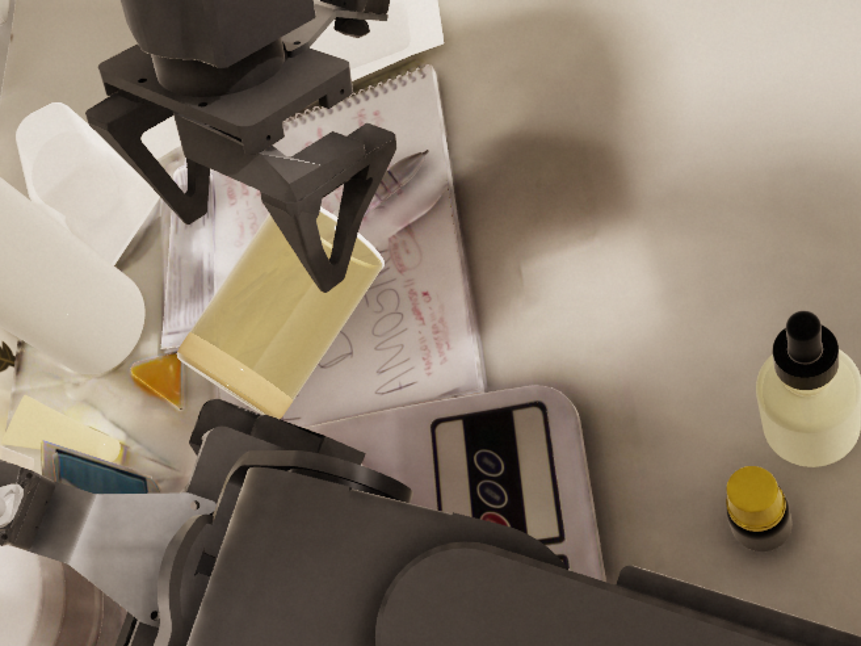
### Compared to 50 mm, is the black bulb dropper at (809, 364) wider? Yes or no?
no

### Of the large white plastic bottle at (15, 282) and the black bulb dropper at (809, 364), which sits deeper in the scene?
the large white plastic bottle

